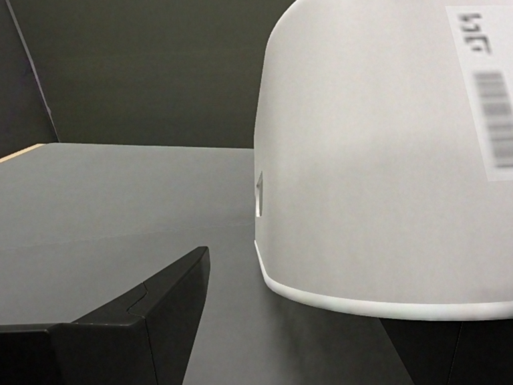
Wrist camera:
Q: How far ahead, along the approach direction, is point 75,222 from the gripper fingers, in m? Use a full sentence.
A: The along-axis distance from the fingertips to point 75,222 works out to 0.166 metres.
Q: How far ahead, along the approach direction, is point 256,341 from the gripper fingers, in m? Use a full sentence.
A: The along-axis distance from the fingertips to point 256,341 works out to 0.035 metres.
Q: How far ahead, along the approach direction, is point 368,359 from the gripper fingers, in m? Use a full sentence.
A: The along-axis distance from the fingertips to point 368,359 works out to 0.023 metres.
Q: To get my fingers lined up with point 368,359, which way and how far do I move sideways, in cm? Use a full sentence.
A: The lateral move that lines the hand up with point 368,359 is 5.6 centimetres to the right.
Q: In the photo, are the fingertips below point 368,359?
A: No.
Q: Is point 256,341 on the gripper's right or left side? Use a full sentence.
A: The lateral correction needed for point 256,341 is to the left.
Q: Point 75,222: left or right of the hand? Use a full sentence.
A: Compared with the jaws, point 75,222 is off to the left.
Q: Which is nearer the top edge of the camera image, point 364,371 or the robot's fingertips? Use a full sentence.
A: The robot's fingertips are closer to the top edge than point 364,371.
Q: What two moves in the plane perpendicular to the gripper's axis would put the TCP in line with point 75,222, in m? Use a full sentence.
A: In the tool frame, pointing the fingers straight at point 75,222 calls for a shift of 0.203 metres to the left and 0.055 metres down.
